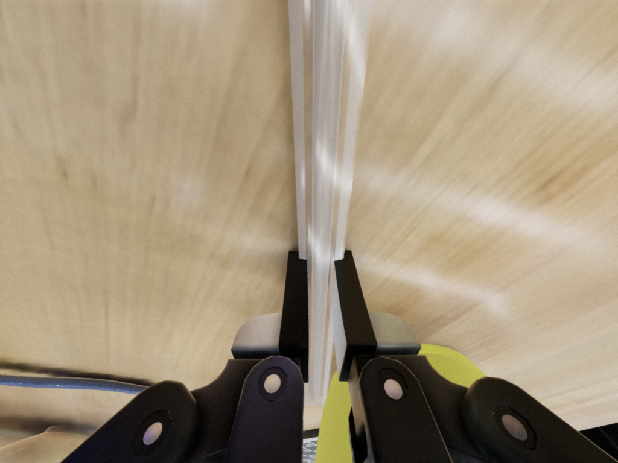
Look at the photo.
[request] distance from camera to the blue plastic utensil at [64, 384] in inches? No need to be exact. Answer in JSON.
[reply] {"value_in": 5}
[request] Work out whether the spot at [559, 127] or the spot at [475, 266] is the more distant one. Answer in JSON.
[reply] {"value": "spot at [475, 266]"}
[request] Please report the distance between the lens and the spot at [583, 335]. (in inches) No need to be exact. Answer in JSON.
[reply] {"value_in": 4}
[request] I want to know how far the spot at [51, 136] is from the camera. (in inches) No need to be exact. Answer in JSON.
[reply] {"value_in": 2}
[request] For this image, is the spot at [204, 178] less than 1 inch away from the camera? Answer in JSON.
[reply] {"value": false}
